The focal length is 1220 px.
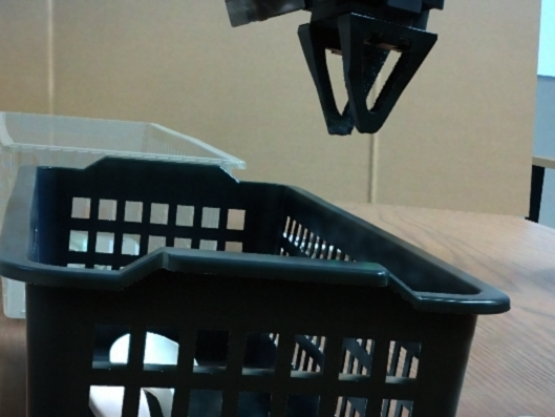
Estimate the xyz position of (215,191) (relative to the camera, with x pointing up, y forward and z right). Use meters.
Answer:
(0.008, 0.569, -0.029)

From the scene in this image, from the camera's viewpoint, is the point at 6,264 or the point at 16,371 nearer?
the point at 6,264

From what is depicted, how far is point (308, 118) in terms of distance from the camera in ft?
4.779

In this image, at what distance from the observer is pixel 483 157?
1.497m

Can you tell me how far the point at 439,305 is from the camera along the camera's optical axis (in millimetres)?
294

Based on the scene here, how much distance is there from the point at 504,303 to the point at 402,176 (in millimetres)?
1187

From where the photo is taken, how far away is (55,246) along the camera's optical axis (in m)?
0.555

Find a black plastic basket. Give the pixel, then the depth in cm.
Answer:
[391,279], 29.0 cm

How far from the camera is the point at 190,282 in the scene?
0.289 meters

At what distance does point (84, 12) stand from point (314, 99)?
0.938 feet

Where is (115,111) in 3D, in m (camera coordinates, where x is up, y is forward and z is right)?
(0.112, 1.417, -0.187)

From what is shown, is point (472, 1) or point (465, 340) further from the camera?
point (472, 1)

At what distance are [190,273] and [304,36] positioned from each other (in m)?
0.592

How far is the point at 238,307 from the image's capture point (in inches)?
11.50

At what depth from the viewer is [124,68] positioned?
4.633 ft

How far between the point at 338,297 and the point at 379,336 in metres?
0.015

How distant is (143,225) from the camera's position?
564 mm

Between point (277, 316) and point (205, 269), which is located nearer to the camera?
point (205, 269)
